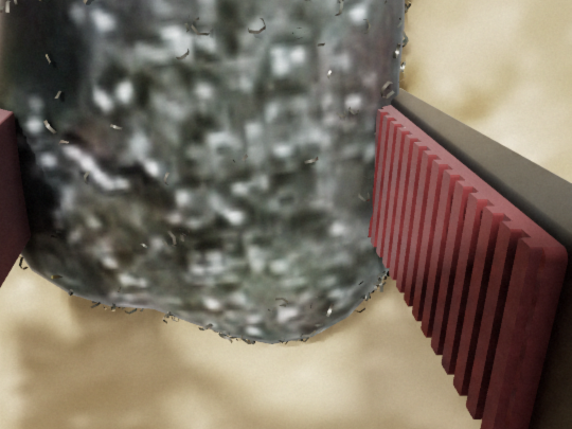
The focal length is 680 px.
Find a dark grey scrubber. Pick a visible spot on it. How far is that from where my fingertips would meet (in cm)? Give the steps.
Where the fingertips would meet: pixel (200, 149), depth ≈ 12.5 cm
Dark grey scrubber: pixel (152, 79), depth ≈ 9.8 cm
Forward = object depth − fingertip depth = 9.8 − 12.5 = -2.7 cm
Right of the fingertips ≈ -0.6 cm
Down from the fingertips ≈ -0.6 cm
Total distance = √(forward² + right² + down²) = √((-2.7)² + (-0.6)² + (-0.6)²) = 2.8 cm
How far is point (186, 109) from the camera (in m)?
0.100
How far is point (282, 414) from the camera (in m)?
0.152
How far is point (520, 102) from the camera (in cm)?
13.6
